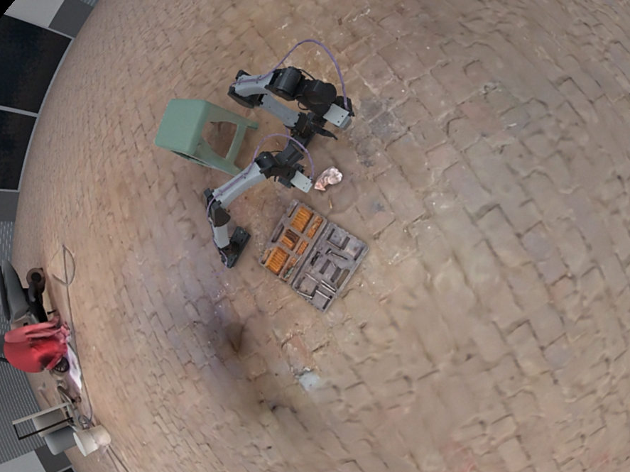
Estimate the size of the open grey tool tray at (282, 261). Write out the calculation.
Actual size ≈ 32.3 cm
Opposite edges: (290, 285), (331, 222)
Apparent size = √((331 - 290)² + (285 - 222)²) = 75 px
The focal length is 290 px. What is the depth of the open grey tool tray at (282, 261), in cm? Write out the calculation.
Depth = focal length · actual size / apparent size = 290 · 32.3 / 75 = 124.9 cm
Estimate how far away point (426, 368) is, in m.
1.114
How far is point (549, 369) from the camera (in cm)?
94.6
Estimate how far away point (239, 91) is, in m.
0.746
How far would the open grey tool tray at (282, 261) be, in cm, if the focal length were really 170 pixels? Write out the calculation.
Depth = focal length · actual size / apparent size = 170 · 32.3 / 75 = 73.2 cm
